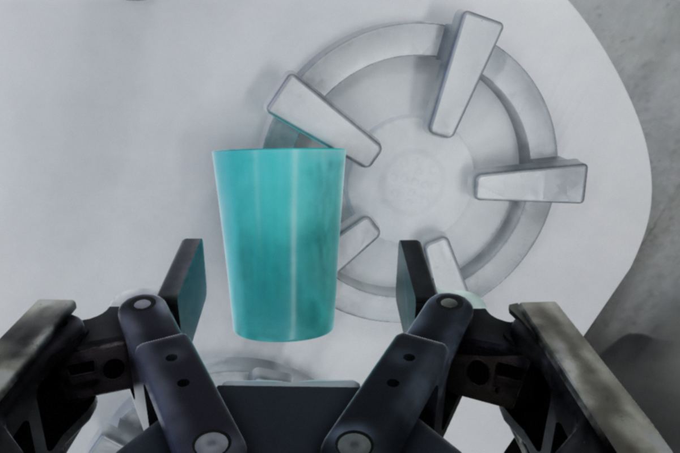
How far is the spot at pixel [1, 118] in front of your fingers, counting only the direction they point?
For the fingertips to be even with the spot at pixel [1, 118], the arm must advance 6.2 cm.
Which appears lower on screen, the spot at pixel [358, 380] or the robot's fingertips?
In the 2D image, the spot at pixel [358, 380] appears lower than the robot's fingertips.
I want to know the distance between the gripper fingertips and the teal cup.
The teal cup is located 1.4 cm from the end effector's fingertips.
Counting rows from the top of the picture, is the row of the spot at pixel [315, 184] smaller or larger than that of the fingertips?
The row number is smaller for the spot at pixel [315, 184].
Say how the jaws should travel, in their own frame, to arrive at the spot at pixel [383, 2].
Measured from the fingertips in the gripper's own frame, the spot at pixel [383, 2] lies 3.1 cm to the right, 7.1 cm up and 8.9 cm forward.
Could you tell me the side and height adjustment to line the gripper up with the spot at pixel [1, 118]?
The in-plane displacement between the gripper axis and the spot at pixel [1, 118] amounts to 12.0 cm to the left and 3.0 cm up.
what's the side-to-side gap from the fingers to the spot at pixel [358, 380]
The sideways correction needed to align the end effector with the spot at pixel [358, 380] is 2.5 cm to the right.
